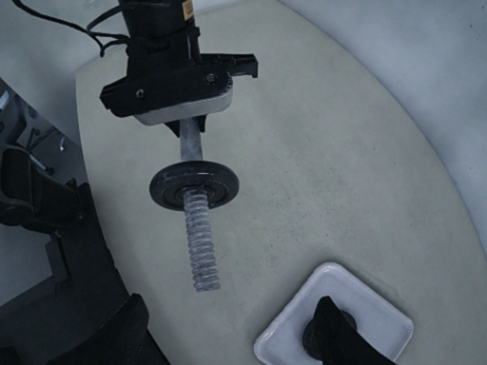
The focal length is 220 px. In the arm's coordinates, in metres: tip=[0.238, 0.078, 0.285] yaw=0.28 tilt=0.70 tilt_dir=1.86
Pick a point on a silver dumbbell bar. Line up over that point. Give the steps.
Silver dumbbell bar: at (192, 211)
Where the gripper would land: (239, 274)
Gap right in the picture ≈ -0.041 m
Gap up in the picture ≈ 0.072 m
Picture right, in the arm's axes = (cos(yaw), sin(yaw)) = (cos(0.28), sin(0.28)) = (0.961, 0.276)
Picture up, in the arm's axes = (-sin(yaw), cos(yaw)) = (-0.276, 0.961)
Move = gap right × picture right + gap up × picture up = -0.041 × (0.961, 0.276) + 0.072 × (-0.276, 0.961) = (-0.059, 0.058) m
Goal = tip + move = (0.238, 0.078) + (-0.059, 0.058) = (0.179, 0.136) m
Distance to move = √((-0.059)² + 0.058²) = 0.083 m
Already lined up (within 0.02 m)? 0.083 ≥ 0.02, so no
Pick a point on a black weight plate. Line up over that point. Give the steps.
Black weight plate: at (221, 192)
Where the gripper would land: (239, 274)
Gap right in the picture ≈ -0.016 m
Gap up in the picture ≈ 0.096 m
Picture right, in the arm's axes = (cos(yaw), sin(yaw)) = (cos(0.28), sin(0.28)) = (0.961, 0.276)
Picture up, in the arm's axes = (-sin(yaw), cos(yaw)) = (-0.276, 0.961)
Move = gap right × picture right + gap up × picture up = -0.016 × (0.961, 0.276) + 0.096 × (-0.276, 0.961) = (-0.042, 0.088) m
Goal = tip + move = (0.238, 0.078) + (-0.042, 0.088) = (0.196, 0.166) m
Distance to move = √((-0.042)² + 0.088²) = 0.098 m
Already lined up (within 0.02 m)? 0.098 ≥ 0.02, so no
